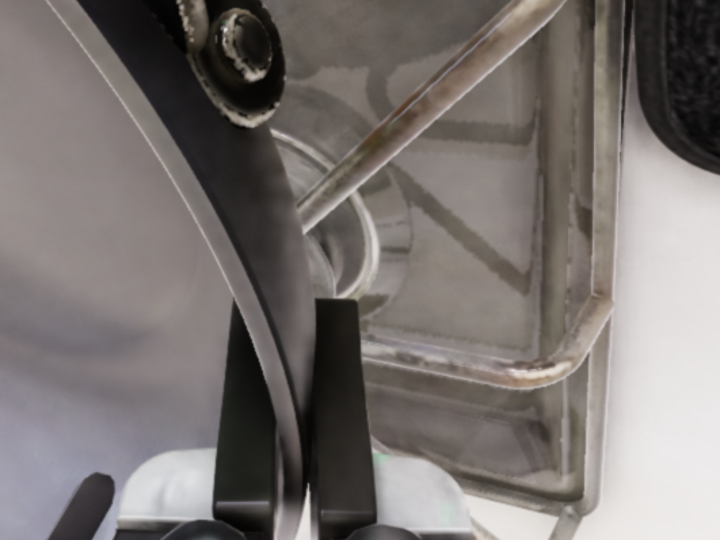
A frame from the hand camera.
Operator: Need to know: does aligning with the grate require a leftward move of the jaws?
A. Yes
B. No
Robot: B.
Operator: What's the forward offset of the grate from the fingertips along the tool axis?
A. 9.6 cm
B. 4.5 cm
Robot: B.
